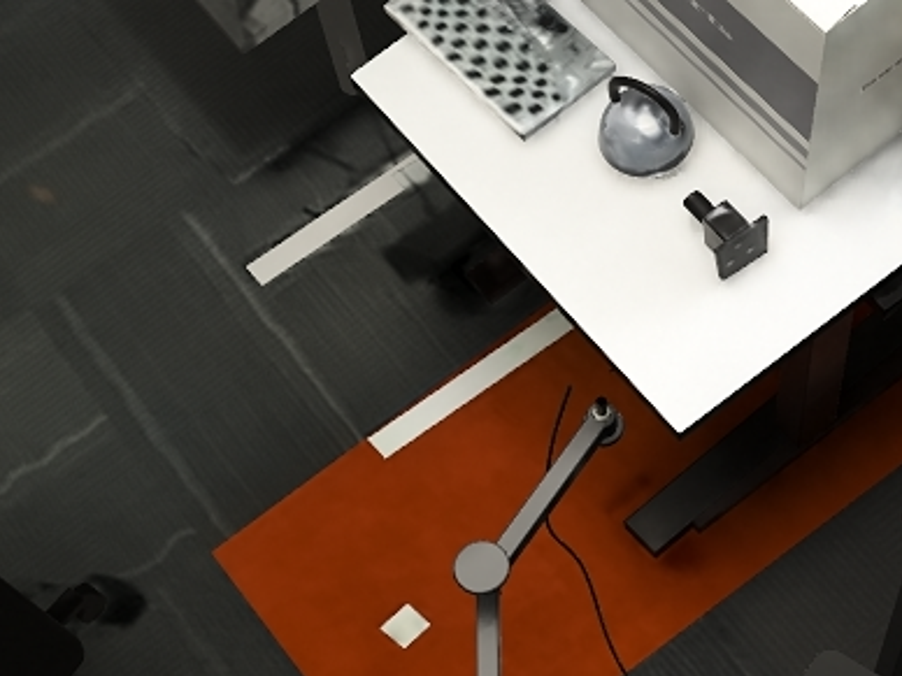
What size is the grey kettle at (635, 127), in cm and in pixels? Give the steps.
Physical size ≈ 12.8 cm
Edge pixels: (600, 120), (692, 140)
Size in pixels = √((692 - 600)² + (140 - 120)²) = 94 px
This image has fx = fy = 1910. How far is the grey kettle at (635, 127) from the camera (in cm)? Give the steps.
Depth = focal length × physical size / size in pixels = 1910 × 12.8 / 94 = 260.1 cm
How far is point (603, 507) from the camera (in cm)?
318.8
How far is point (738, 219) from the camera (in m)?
2.507
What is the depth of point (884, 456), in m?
3.131
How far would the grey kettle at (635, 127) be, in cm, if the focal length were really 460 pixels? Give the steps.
Depth = focal length × physical size / size in pixels = 460 × 12.8 / 94 = 62.6 cm
